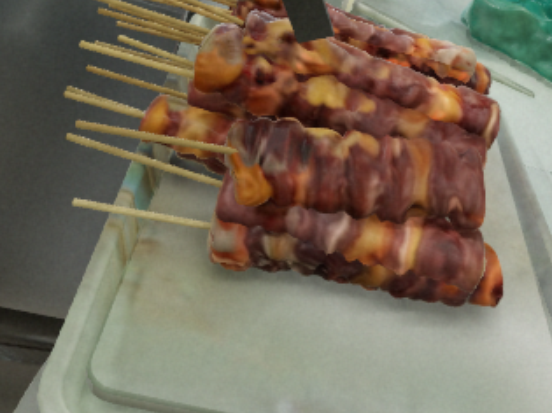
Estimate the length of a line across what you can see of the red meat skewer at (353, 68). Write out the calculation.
Physical size ~ 19.3 cm
Edges: (243, 24), (500, 127)
Apparent size = sqrt((500 - 243)**2 + (127 - 24)**2) = 277 px
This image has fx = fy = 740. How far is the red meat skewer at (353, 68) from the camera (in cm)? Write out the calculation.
Distance = focal length * physical size / apparent size = 740 * 19.3 / 277 = 51.6 cm
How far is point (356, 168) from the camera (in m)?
0.469
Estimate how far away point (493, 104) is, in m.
0.537
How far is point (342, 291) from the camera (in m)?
0.486
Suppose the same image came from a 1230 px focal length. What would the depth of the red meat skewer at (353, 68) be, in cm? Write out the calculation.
Distance = focal length * physical size / apparent size = 1230 * 19.3 / 277 = 85.7 cm
